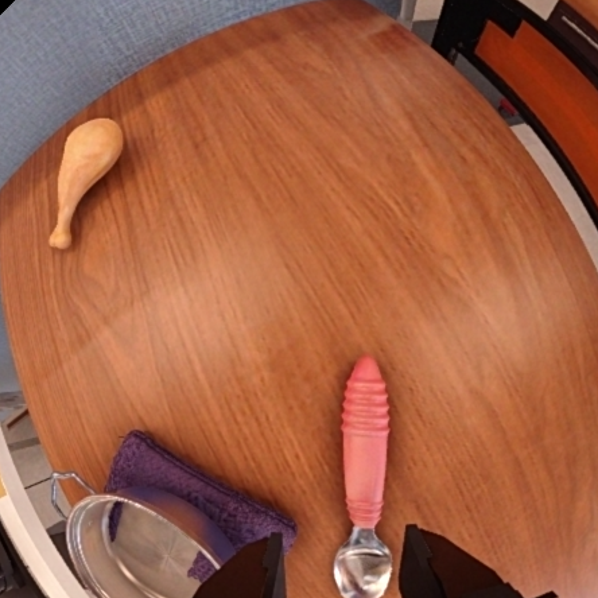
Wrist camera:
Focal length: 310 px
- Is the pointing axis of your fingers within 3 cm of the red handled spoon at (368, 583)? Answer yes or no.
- No.
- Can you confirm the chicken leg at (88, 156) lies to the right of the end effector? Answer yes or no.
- No.
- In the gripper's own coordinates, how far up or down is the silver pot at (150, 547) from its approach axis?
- 4.3 cm down in the tool frame.
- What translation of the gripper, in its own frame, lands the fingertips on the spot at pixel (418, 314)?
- It's 4.0 cm to the right, 8.3 cm up and 6.1 cm forward.
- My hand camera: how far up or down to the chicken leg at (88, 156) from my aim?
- The chicken leg at (88, 156) is 17.8 cm up.
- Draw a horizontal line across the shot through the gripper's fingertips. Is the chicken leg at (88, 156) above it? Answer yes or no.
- Yes.
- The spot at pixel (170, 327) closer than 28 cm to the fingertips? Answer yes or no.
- Yes.
